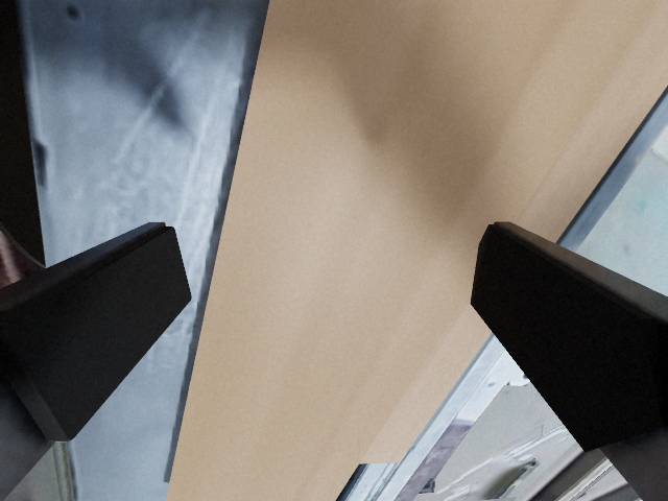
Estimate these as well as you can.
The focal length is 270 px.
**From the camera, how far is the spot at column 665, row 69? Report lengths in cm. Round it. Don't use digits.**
Sixteen centimetres

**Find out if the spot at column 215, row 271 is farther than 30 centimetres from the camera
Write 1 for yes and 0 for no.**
0

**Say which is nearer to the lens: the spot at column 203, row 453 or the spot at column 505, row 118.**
The spot at column 505, row 118

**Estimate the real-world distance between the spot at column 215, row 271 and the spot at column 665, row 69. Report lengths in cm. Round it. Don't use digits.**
Twenty-seven centimetres

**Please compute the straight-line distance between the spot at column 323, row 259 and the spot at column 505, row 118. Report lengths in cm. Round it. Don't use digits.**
Twelve centimetres

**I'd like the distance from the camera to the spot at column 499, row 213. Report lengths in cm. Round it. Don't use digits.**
Sixteen centimetres

